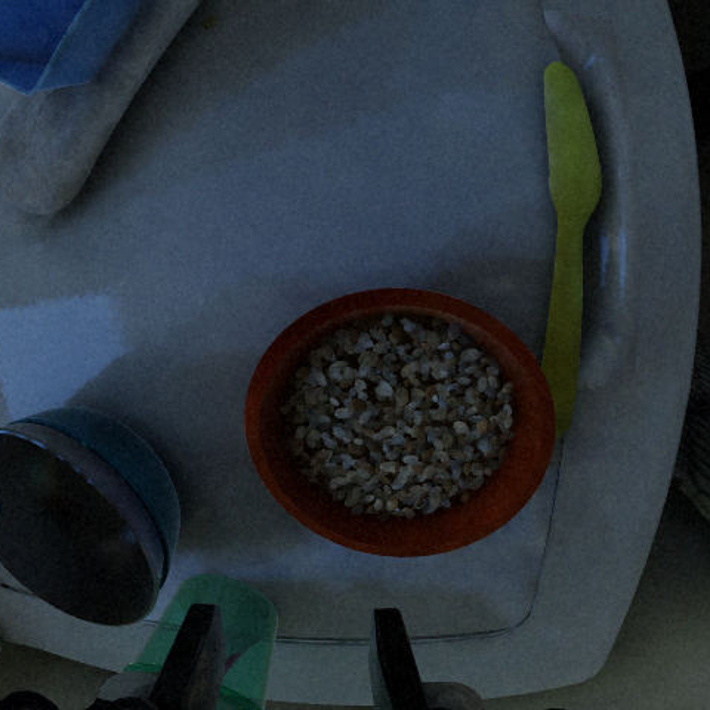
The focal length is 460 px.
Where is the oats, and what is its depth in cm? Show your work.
Pixel: (355, 429)
Edges: (322, 491), (474, 339)
Span in pixels = √((474 − 322)² + (491 − 339)²) = 215 px
Physical span ≈ 8.9 cm
Distance = focal length × physical span / span in pixels = 460 × 8.9 / 215 = 19.0 cm
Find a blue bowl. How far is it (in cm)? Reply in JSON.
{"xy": [130, 465], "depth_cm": 18.3}
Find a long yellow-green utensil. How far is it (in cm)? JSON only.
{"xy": [564, 324], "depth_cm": 18.0}
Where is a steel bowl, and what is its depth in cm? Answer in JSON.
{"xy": [93, 549], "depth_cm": 22.7}
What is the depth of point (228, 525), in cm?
23.0
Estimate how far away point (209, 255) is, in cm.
18.8
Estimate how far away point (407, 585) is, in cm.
23.3
